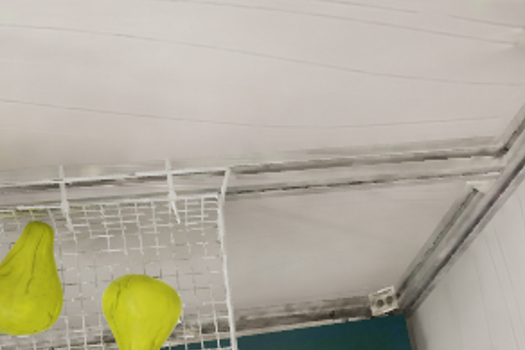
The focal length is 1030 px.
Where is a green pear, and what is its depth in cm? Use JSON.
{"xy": [36, 293], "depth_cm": 81.9}
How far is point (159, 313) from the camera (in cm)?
83.0
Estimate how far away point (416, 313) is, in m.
1.327
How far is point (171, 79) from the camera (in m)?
0.734
